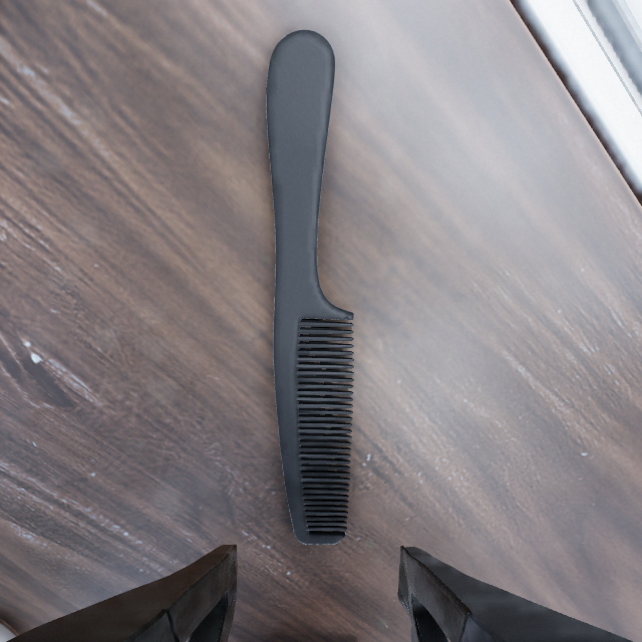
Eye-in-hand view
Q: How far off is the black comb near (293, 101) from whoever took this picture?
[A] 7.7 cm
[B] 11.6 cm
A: B
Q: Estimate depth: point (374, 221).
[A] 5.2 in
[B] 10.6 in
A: A
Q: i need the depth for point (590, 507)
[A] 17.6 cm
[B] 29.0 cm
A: A
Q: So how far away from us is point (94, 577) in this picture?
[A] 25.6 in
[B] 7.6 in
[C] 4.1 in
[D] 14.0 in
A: B
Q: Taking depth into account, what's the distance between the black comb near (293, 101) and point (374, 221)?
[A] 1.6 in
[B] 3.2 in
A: A
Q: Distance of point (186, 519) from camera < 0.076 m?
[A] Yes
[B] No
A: B
